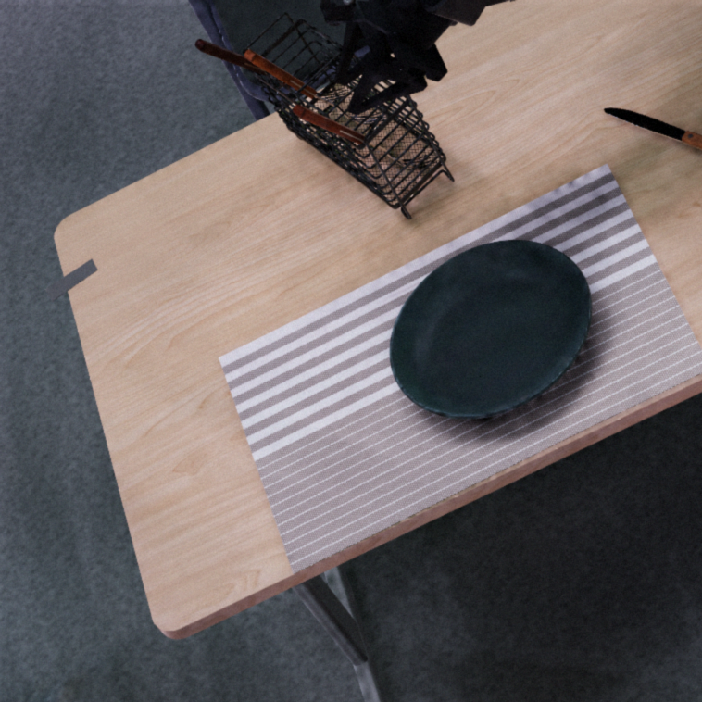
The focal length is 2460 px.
**Question:** Check whether the width of the round plate at (493, 357) is under 0.41 m.
[A] No [B] Yes
**Answer:** [B]

**Question:** Quick one: depth of the round plate at (493, 357)?
[A] 2.43 m [B] 4.61 m
**Answer:** [A]

